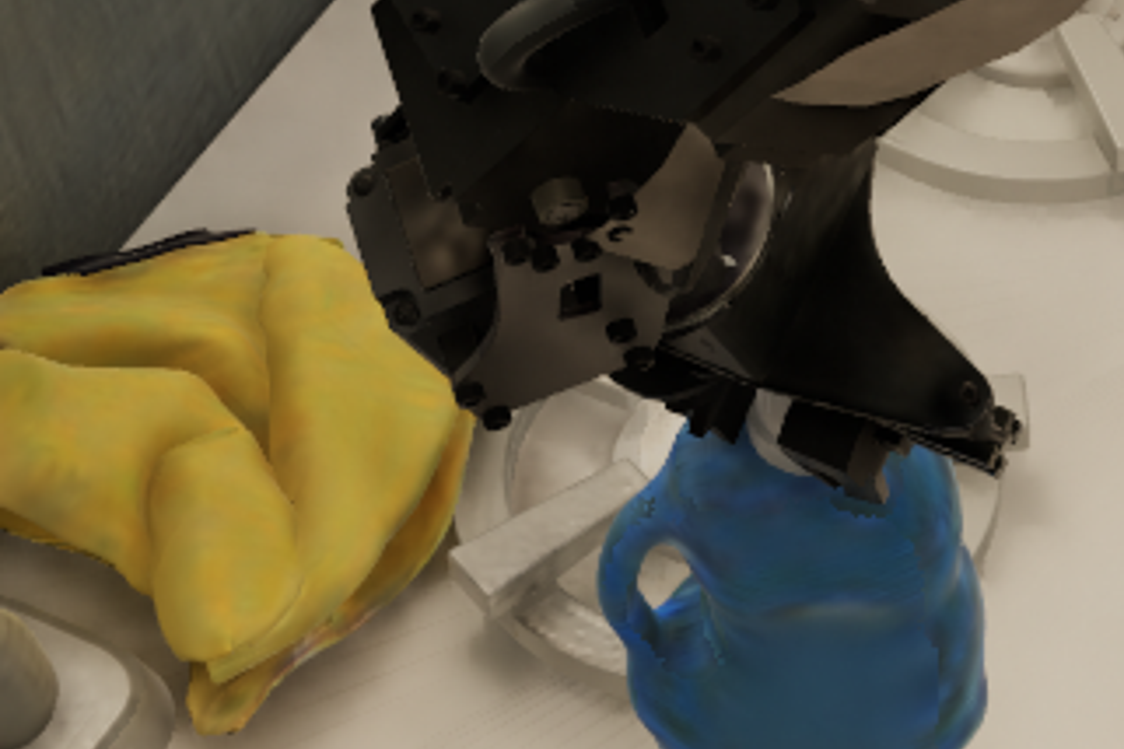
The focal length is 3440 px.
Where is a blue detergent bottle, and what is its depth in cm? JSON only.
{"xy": [814, 687], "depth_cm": 67.4}
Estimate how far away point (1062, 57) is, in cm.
87.1
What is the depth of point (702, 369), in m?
0.583
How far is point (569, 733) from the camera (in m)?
0.767
